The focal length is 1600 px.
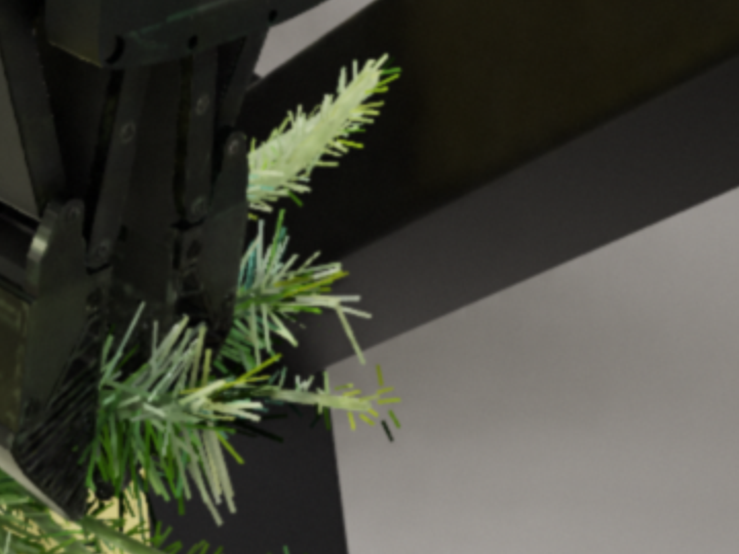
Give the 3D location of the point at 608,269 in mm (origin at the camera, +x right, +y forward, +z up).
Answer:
(342, 2319, 11)

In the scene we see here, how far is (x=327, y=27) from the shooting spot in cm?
210.6

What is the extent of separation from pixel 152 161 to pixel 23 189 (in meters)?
0.04

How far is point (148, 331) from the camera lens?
1.178 ft

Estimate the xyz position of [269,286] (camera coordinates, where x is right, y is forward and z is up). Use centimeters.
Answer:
(-2.6, 41.0, -0.2)

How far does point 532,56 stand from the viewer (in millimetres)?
874

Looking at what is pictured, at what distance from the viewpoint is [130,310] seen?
1.181 ft

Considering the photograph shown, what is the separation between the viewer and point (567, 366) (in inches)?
86.49

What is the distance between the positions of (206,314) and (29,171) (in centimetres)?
7.9

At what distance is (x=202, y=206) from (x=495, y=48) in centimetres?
57.3

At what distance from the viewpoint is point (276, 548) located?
4.545ft

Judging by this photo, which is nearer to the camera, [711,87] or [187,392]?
[187,392]

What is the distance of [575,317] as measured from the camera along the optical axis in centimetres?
224.0

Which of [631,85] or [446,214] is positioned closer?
[631,85]

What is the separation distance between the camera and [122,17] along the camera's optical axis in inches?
10.72

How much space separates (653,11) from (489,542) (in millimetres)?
1276

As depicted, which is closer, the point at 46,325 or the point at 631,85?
the point at 46,325

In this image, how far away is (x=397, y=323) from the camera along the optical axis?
3.808ft

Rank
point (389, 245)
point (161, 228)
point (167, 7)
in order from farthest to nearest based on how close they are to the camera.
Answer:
1. point (389, 245)
2. point (161, 228)
3. point (167, 7)

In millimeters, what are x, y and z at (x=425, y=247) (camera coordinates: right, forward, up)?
(35, 1003, 19)

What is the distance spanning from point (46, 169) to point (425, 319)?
0.87 m

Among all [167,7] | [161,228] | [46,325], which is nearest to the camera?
[167,7]

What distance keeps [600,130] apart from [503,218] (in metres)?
0.13
